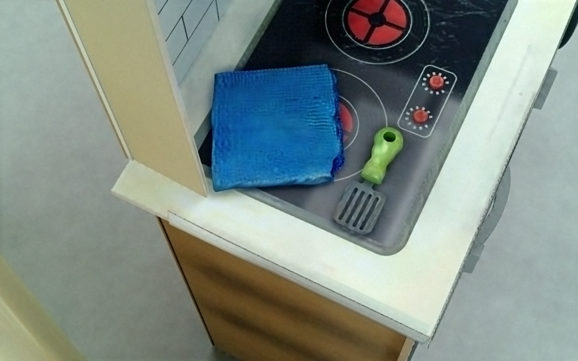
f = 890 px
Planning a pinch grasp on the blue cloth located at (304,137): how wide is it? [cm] 10.7 cm
